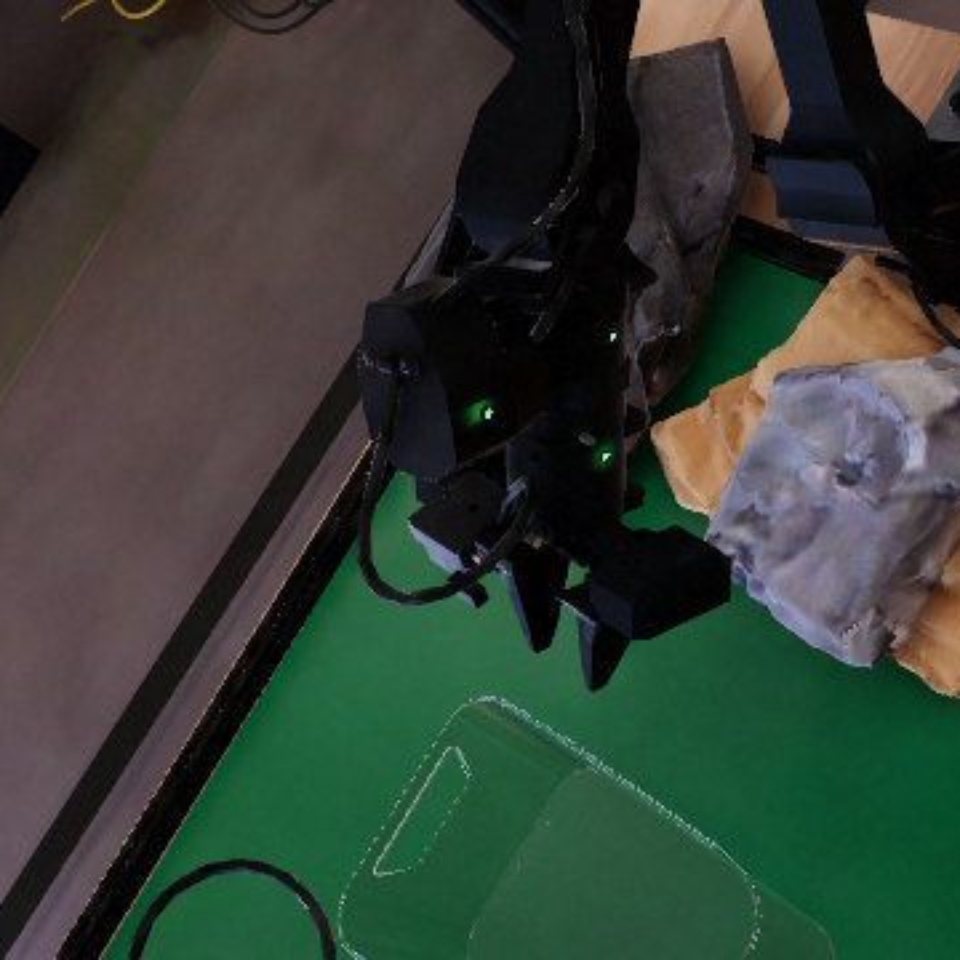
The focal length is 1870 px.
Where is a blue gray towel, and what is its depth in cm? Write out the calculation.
Position in the image: (921, 470)
Edges: (794, 632), (919, 357)
Apparent size = √((919 - 794)² + (632 - 357)²) = 302 px
Physical size ≈ 16.6 cm
Depth = focal length × physical size / apparent size = 1870 × 16.6 / 302 = 102.8 cm
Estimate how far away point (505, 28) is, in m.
2.60
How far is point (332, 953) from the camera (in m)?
0.82
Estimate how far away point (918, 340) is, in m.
1.05
